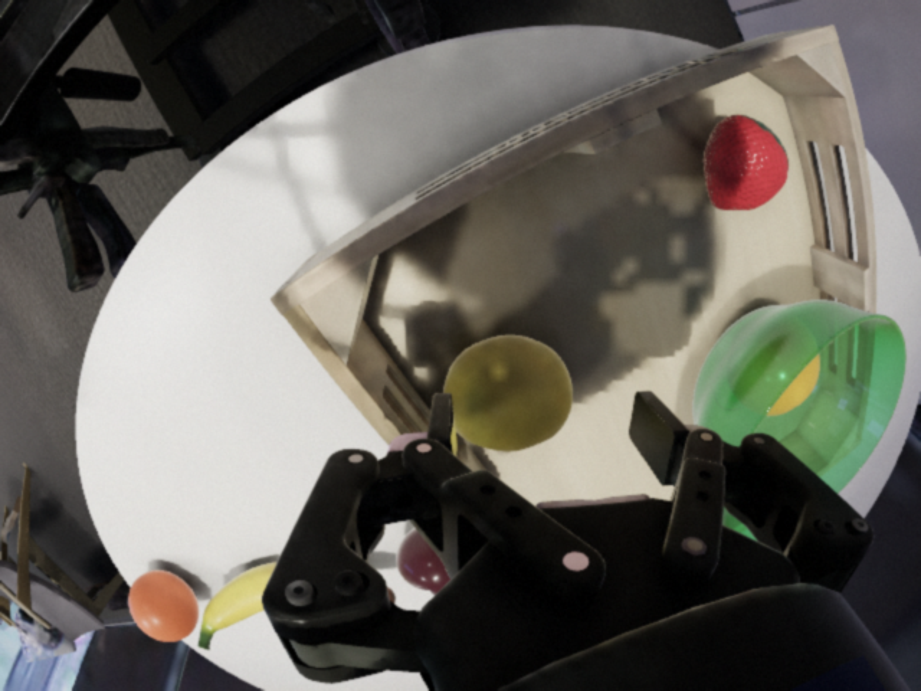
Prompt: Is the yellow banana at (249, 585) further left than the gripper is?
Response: Yes

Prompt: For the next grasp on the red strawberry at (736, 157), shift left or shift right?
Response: Right, no doubt.

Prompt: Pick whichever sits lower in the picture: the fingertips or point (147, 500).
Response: In the picture, point (147, 500) appears lower than the fingertips.

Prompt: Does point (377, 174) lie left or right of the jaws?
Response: Looks like left.

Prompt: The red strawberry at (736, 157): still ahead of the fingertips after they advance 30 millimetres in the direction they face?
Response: No

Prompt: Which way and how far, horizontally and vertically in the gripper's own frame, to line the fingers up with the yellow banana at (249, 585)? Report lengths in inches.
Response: You'd move 7.7 inches to the left and 7.2 inches down.

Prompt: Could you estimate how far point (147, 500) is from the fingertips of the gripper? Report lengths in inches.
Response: Approximately 12.3 inches.

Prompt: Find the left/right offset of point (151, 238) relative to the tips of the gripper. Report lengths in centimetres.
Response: Probably 19.5 centimetres to the left.

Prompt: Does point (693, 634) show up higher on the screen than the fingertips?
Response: No.

